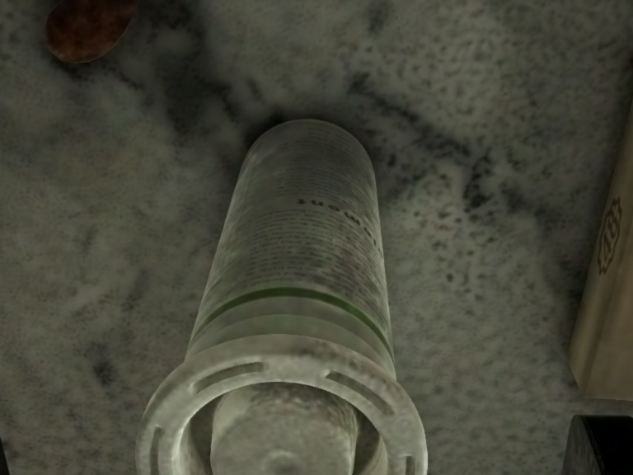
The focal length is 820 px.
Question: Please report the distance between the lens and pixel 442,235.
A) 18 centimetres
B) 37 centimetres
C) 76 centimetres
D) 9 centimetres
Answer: A) 18 centimetres

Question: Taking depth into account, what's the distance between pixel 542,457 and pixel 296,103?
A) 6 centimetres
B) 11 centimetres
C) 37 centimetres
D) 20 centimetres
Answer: B) 11 centimetres

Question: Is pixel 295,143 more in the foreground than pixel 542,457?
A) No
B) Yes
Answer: B) Yes

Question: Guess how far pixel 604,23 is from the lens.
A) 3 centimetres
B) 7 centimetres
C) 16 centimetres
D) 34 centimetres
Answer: C) 16 centimetres

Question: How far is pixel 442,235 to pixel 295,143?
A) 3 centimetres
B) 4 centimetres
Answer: B) 4 centimetres

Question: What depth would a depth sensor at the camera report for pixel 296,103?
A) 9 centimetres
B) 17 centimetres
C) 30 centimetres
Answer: B) 17 centimetres

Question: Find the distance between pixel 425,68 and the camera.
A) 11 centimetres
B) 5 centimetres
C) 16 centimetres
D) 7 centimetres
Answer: C) 16 centimetres

